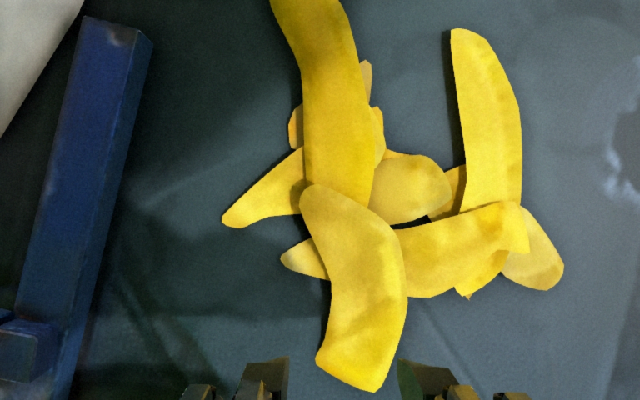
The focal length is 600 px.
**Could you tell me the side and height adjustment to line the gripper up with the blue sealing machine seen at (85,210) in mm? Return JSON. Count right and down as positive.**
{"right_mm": -110, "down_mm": -57}

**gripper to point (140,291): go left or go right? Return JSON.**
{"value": "left"}

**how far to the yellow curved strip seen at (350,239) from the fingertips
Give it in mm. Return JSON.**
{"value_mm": 61}

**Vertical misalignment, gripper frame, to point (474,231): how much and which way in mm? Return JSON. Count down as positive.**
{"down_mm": -47}

